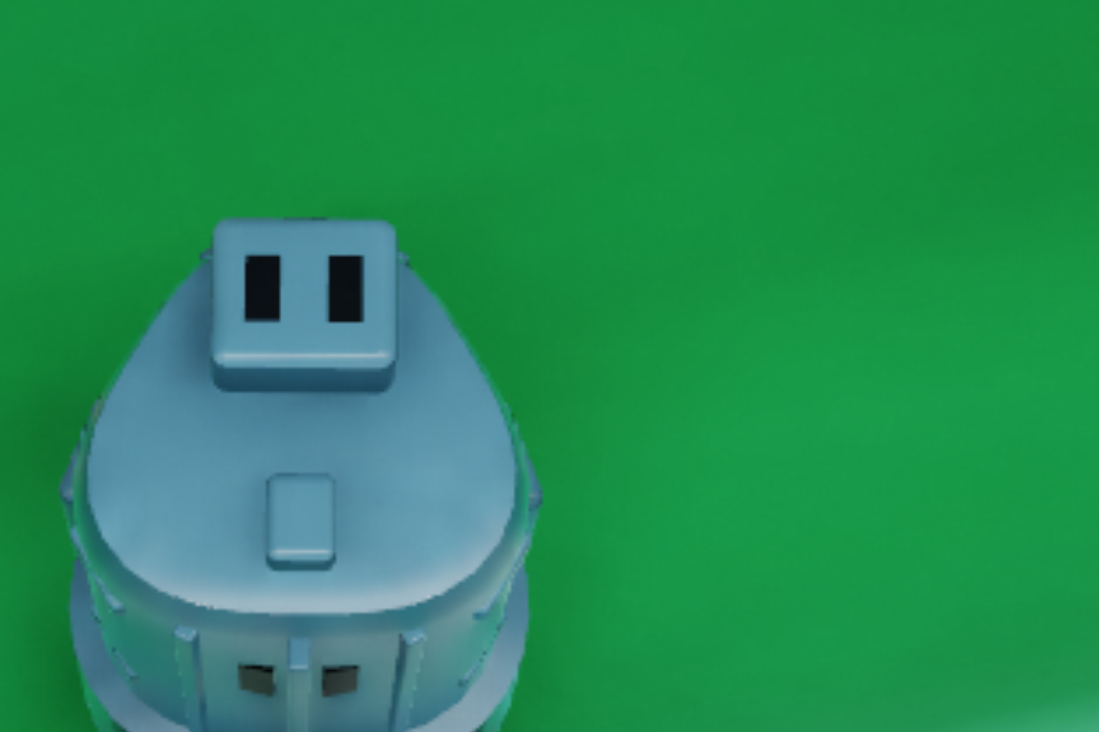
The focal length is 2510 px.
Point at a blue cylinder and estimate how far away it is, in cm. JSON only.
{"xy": [222, 481], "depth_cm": 20.0}
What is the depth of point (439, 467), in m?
0.200
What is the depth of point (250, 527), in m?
0.199
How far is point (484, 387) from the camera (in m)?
0.203
